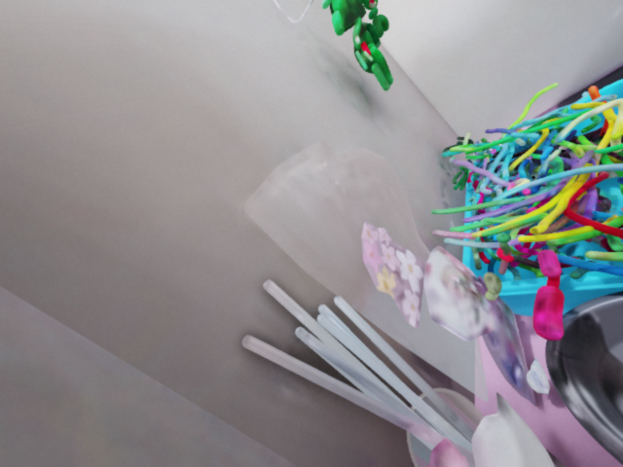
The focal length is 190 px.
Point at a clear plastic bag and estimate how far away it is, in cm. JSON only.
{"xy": [363, 237], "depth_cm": 19.9}
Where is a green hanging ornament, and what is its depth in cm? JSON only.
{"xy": [365, 49], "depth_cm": 28.4}
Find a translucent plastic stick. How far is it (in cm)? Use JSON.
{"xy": [266, 347], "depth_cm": 12.7}
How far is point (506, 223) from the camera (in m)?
0.213
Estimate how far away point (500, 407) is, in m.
0.128
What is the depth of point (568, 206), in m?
0.204
